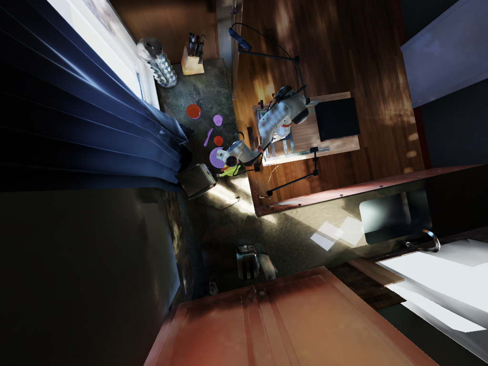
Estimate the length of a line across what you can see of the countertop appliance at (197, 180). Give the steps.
Actual size ≈ 20.3 cm
Opposite edges: (190, 167), (205, 192)
Size in pixels = √((205 - 190)² + (192 - 167)²) = 29 px
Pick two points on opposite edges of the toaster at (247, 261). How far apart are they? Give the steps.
Actual size ≈ 15.8 cm
Opposite edges: (237, 263), (257, 261)
Size in pixels = √((257 - 237)² + (263 - 261)²) = 20 px
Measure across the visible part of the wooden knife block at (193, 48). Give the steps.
Actual size ≈ 31.8 cm
Opposite edges: (192, 74), (194, 34)
Size in pixels = √((194 - 192)² + (74 - 34)²) = 40 px
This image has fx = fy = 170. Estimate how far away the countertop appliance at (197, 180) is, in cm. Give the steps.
Depth = focal length · actual size / size in pixels = 170 · 20.3 / 29 = 119.0 cm
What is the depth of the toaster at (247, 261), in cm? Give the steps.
Depth = focal length · actual size / size in pixels = 170 · 15.8 / 20 = 134.3 cm
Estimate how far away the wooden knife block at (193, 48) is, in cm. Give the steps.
Depth = focal length · actual size / size in pixels = 170 · 31.8 / 40 = 135.2 cm
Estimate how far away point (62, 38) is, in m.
0.498
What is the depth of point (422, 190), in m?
1.723
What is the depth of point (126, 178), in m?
0.678
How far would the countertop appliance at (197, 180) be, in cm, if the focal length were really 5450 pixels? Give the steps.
Depth = focal length · actual size / size in pixels = 5450 · 20.3 / 29 = 3815.0 cm
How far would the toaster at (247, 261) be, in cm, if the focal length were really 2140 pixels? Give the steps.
Depth = focal length · actual size / size in pixels = 2140 · 15.8 / 20 = 1690.6 cm
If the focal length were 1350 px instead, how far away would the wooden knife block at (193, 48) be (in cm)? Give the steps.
Depth = focal length · actual size / size in pixels = 1350 · 31.8 / 40 = 1073.2 cm
